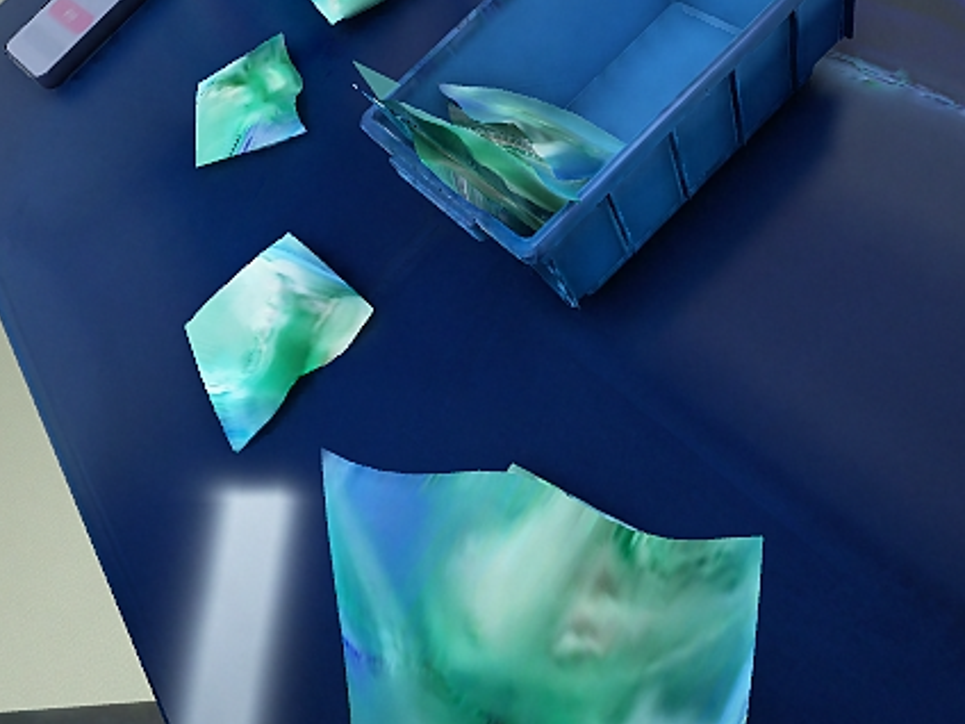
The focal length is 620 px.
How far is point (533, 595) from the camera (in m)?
0.097
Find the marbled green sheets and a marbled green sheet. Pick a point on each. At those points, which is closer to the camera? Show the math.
Marbled green sheets: at (567, 144), depth: about 19.1 cm
Marbled green sheet: at (242, 338), depth: about 25.0 cm
Comparison: 19.1 < 25.0
Closer: marbled green sheets
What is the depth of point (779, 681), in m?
0.166
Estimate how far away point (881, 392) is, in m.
0.184
